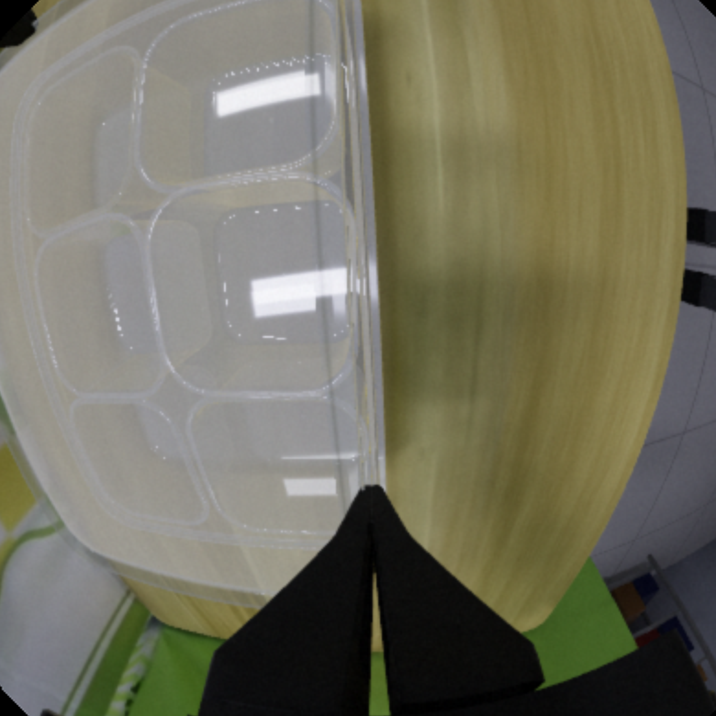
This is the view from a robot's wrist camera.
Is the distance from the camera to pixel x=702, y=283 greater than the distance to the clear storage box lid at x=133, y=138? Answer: yes
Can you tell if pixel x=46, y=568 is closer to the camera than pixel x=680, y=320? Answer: yes
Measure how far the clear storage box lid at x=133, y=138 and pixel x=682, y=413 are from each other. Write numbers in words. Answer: seventy-four inches
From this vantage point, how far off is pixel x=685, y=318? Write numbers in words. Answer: thirty-five inches
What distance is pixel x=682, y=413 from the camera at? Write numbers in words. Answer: forty-one inches
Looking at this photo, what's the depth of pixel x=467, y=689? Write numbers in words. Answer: one inch
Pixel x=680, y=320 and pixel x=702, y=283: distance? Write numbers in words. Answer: thirty-nine inches
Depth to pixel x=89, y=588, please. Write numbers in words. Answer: ten inches
